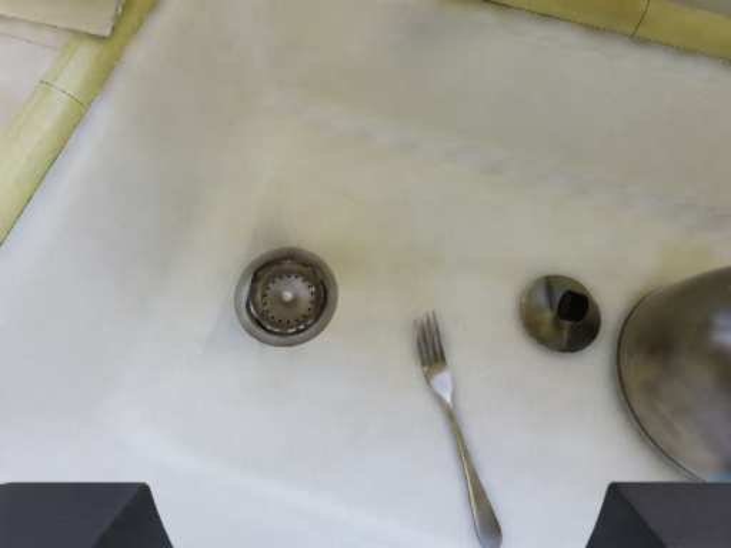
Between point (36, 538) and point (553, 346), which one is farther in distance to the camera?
point (553, 346)

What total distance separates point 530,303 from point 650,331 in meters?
0.100

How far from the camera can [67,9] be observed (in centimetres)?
29.1

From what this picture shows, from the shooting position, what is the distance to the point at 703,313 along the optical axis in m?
0.318

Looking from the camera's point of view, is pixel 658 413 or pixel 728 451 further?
pixel 658 413

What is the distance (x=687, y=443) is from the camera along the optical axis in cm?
32.7

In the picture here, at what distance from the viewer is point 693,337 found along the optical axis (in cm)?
31.5

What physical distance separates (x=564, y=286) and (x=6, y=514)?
438 millimetres

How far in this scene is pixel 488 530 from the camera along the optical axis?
1.145 feet

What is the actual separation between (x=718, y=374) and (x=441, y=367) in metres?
0.208

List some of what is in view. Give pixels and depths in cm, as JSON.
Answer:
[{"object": "silver fork", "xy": [481, 510], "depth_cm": 35.3}, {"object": "strainer basket", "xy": [296, 287], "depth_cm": 43.5}]

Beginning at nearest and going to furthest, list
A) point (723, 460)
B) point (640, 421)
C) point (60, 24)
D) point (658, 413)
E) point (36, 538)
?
point (36, 538)
point (60, 24)
point (723, 460)
point (658, 413)
point (640, 421)

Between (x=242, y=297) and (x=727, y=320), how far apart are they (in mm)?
410

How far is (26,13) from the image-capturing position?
0.950 feet

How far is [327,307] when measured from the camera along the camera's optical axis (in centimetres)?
41.6

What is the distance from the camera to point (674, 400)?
32.4 centimetres

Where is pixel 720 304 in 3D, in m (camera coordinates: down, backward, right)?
(0.023, -0.313, 0.271)

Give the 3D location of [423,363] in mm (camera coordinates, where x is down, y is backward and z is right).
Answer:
(86, -394, 56)
